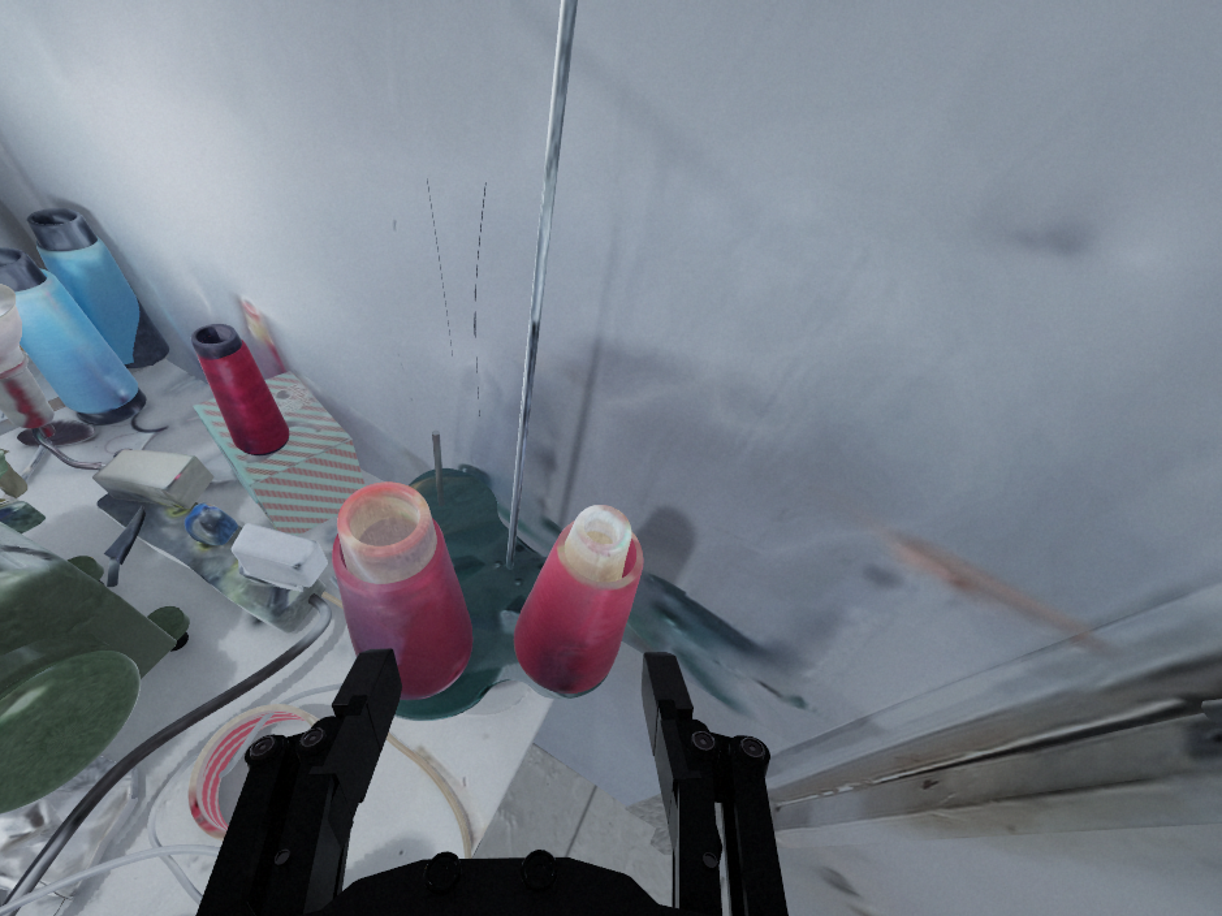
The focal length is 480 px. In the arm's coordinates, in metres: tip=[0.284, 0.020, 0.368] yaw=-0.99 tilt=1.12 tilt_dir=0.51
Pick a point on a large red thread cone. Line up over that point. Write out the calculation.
Large red thread cone: pixel (562, 631)
Spot straight below the gripper: (486, 801)
Gap right in the image ≈ 0.034 m
Gap up in the image ≈ 0.066 m
Image right, in the arm's axes = (cos(yaw), sin(yaw)) = (cos(-0.99), sin(-0.99)) = (0.549, -0.836)
Image up, in the arm's axes = (-sin(yaw), cos(yaw)) = (0.836, 0.549)
Move = gap right * image right + gap up * image up = 0.034 * (0.549, -0.836) + 0.066 * (0.836, 0.549) = (0.074, 0.008) m
Goal = tip + move = (0.284, 0.020) + (0.074, 0.008) = (0.358, 0.028) m
Length of the move = sqrt(0.074^2 + 0.008^2) = 0.074 m
Lined up already (within 0.02 m)? 0.074 >= 0.02, so no
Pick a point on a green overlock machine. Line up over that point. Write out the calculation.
Green overlock machine: pixel (18, 666)
Spot straight below the gripper: (486, 801)
Gap right in the image ≈ -0.281 m
Gap up in the image ≈ 0.049 m
Image right, in the arm's axes = (cos(yaw), sin(yaw)) = (cos(-0.99), sin(-0.99)) = (0.549, -0.836)
Image up, in the arm's axes = (-sin(yaw), cos(yaw)) = (0.836, 0.549)
Move = gap right * image right + gap up * image up = -0.281 * (0.549, -0.836) + 0.049 * (0.836, 0.549) = (-0.113, 0.262) m
Goal = tip + move = (0.284, 0.020) + (-0.113, 0.262) = (0.171, 0.282) m
Length of the move = sqrt((-0.113)^2 + 0.262^2) = 0.285 m
Lined up already (within 0.02 m)? 0.285 >= 0.02, so no
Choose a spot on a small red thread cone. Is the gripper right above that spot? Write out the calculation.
Small red thread cone: pixel (233, 370)
Spot straight below the gripper: (486, 801)
Gap right in the image ≈ -0.230 m
Gap up in the image ≈ 0.269 m
Image right, in the arm's axes = (cos(yaw), sin(yaw)) = (cos(-0.99), sin(-0.99)) = (0.549, -0.836)
Image up, in the arm's axes = (-sin(yaw), cos(yaw)) = (0.836, 0.549)
Move = gap right * image right + gap up * image up = -0.230 * (0.549, -0.836) + 0.269 * (0.836, 0.549) = (0.099, 0.340) m
Goal = tip + move = (0.284, 0.020) + (0.099, 0.340) = (0.383, 0.360) m
Length of the move = sqrt(0.099^2 + 0.340^2) = 0.354 m
Lined up (within 0.02 m)? 0.354 >= 0.02, so no
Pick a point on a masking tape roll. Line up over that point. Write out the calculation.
Masking tape roll: pixel (202, 789)
Spot straight below the gripper: (486, 801)
Gap right in the image ≈ -0.203 m
Gap up in the image ≈ 0.000 m
Image right, in the arm's axes = (cos(yaw), sin(yaw)) = (cos(-0.99), sin(-0.99)) = (0.549, -0.836)
Image up, in the arm's axes = (-sin(yaw), cos(yaw)) = (0.836, 0.549)
Move = gap right * image right + gap up * image up = -0.203 * (0.549, -0.836) + 0.000 * (0.836, 0.549) = (-0.111, 0.170) m
Goal = tip + move = (0.284, 0.020) + (-0.111, 0.170) = (0.173, 0.190) m
Length of the move = sqrt((-0.111)^2 + 0.170^2) = 0.203 m
Lined up already (within 0.02 m)? 0.203 >= 0.02, so no
